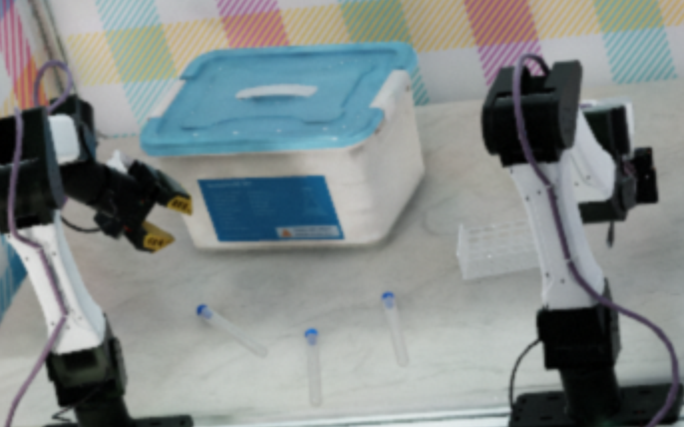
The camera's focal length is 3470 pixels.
Let me know the depth of the white plastic storage box at (284, 192).

Its depth is about 14.7 feet.

depth from camera for the clear test tube rack at (509, 250)

14.2 feet, roughly.

Camera distance of the blue storage box lid at (328, 104)?

I'd estimate 14.6 feet.

Please determine how far apart the blue storage box lid at (328, 104) and the white plastic storage box at (284, 192) are.

They're about 0.4 feet apart.

What's the as-the-crow-flies distance from the clear test tube rack at (509, 250) to the spot at (421, 82)?

Around 1.6 feet, point to point.

the depth at the spot at (266, 388)?

It's about 14.0 feet away.

Tell me how far into the scene the spot at (50, 220) sits, measured from the camera.

About 13.1 feet.

